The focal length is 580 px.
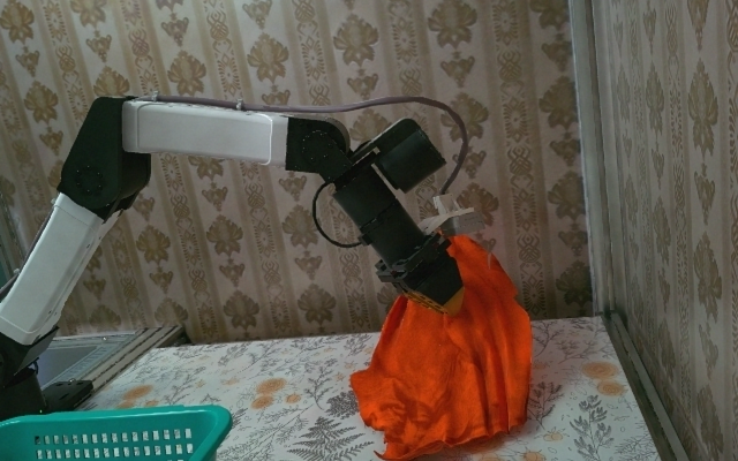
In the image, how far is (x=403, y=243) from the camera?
643mm

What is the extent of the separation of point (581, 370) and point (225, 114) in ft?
1.607

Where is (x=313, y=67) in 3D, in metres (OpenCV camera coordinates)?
(-0.084, -0.246, 0.871)

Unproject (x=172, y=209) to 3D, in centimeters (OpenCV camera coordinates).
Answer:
(-33.7, -3.7, 99.1)

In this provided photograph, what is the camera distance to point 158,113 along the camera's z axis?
0.621 metres

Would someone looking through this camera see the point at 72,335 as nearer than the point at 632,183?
No

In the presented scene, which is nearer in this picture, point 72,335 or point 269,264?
point 269,264

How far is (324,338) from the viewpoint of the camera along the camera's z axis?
0.875 m

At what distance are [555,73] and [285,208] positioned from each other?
456 millimetres

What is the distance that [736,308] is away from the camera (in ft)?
1.339

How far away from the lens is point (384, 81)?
0.853 meters

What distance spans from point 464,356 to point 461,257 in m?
0.163

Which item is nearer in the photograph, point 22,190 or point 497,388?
point 497,388

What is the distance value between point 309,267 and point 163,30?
44.2cm

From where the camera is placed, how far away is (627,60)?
65.9 centimetres

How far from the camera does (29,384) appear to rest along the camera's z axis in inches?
28.82

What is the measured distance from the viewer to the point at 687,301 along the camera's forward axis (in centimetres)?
53.0

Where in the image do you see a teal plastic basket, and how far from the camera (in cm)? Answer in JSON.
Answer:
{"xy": [22, 429], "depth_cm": 54.4}
